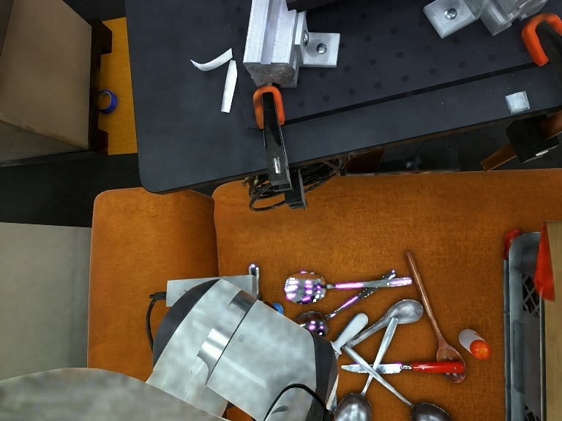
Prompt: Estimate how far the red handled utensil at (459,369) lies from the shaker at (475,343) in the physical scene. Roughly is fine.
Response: ~0.07 m

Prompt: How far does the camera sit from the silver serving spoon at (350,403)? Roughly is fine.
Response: ~0.57 m

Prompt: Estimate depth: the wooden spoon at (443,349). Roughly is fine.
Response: ~0.54 m

